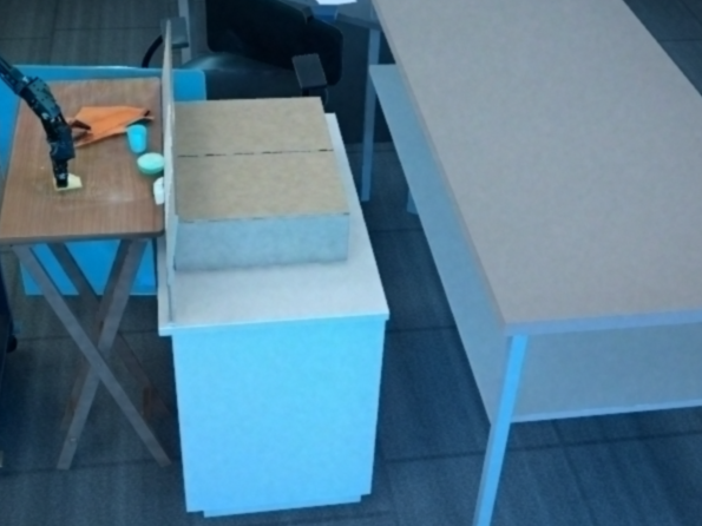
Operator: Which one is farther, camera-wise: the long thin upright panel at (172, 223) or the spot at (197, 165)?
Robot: The spot at (197, 165).
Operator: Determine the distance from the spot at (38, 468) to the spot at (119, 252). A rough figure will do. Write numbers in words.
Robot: Two feet.
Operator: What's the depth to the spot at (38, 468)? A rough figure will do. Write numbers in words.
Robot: Nine feet.
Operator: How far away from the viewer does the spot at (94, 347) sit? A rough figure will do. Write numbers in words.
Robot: Eight feet.
